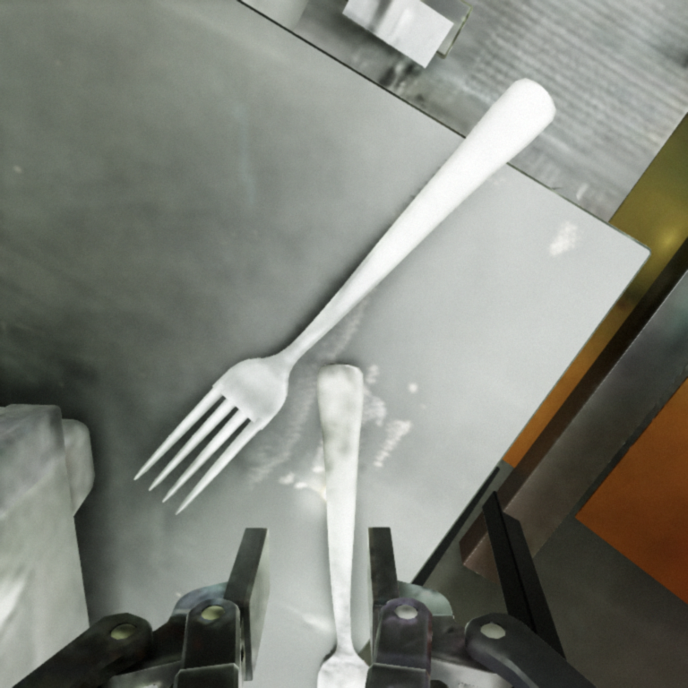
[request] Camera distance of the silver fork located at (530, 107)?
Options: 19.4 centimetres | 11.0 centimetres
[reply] 19.4 centimetres
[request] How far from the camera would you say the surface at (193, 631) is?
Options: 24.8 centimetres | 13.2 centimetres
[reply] 13.2 centimetres
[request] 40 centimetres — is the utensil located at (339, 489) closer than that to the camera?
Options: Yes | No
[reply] Yes
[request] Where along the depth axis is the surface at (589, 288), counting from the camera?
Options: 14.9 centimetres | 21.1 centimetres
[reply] 21.1 centimetres
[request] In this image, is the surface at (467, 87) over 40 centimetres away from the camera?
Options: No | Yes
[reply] Yes
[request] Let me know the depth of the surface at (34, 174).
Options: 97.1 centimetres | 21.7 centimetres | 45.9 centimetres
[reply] 21.7 centimetres
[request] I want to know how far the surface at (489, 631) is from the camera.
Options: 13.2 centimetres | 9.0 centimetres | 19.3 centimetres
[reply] 13.2 centimetres
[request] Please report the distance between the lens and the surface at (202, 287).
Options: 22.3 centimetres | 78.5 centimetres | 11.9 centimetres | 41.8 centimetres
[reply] 22.3 centimetres
